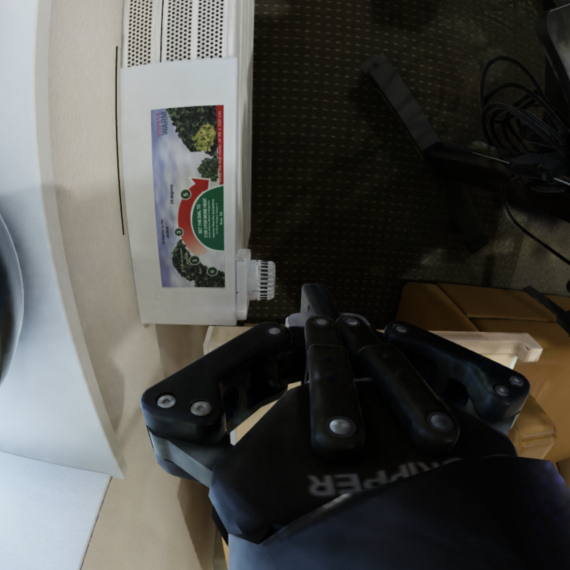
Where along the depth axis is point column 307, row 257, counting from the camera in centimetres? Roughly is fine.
103 cm, roughly.

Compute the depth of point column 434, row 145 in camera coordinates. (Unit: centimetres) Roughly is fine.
Close to 82 cm.

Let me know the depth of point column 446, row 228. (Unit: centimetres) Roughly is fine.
Its depth is about 101 cm.

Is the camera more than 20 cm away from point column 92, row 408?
Yep

